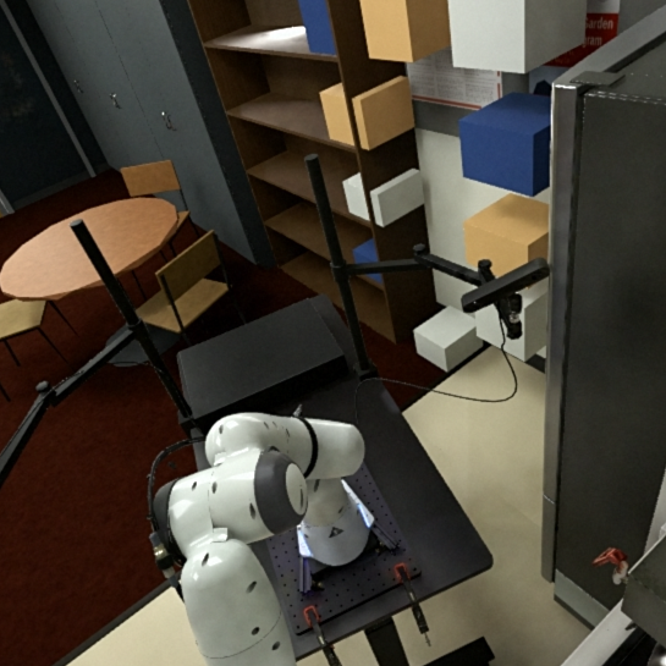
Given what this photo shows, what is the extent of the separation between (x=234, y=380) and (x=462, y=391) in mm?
1367

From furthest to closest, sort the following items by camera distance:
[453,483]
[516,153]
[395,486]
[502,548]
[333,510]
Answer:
[453,483], [502,548], [516,153], [395,486], [333,510]

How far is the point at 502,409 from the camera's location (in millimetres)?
2549

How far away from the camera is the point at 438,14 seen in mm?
1853

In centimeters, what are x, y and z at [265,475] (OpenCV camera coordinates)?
(-8.6, 18.3, 70.3)

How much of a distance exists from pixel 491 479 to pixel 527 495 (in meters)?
0.152

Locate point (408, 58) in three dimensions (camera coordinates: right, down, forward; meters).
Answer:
(0.254, -0.919, 1.879)

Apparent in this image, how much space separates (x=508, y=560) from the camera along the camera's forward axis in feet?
6.588

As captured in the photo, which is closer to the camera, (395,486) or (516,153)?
(395,486)

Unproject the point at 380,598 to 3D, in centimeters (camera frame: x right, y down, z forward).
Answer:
(10.3, 57.6, 118.6)

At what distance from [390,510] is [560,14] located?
140.1 centimetres

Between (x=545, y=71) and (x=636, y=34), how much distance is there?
1.026 m

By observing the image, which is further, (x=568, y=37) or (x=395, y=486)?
(x=568, y=37)

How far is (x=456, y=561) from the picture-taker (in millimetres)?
1208

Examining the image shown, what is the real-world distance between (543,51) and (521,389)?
60.10 inches

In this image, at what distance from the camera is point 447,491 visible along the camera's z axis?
4.410ft

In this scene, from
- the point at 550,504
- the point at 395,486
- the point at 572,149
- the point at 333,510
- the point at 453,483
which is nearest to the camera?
the point at 572,149

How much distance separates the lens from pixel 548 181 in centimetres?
176.0

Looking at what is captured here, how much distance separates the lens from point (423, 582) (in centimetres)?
119.0

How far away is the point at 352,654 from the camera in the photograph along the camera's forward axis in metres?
1.878

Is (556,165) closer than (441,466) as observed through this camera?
Yes

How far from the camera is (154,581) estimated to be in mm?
2261

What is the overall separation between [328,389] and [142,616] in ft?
4.192
